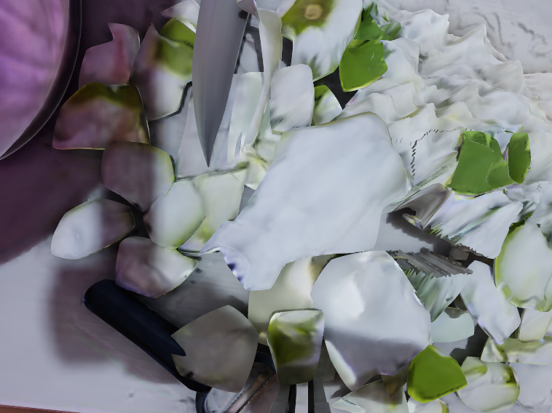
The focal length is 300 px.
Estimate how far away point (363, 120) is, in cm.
13.7
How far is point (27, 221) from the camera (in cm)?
19.4
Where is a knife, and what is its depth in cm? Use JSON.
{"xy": [207, 89], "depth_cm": 17.0}
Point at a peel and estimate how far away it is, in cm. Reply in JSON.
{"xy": [327, 17], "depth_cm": 14.5}
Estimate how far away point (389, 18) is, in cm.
16.8
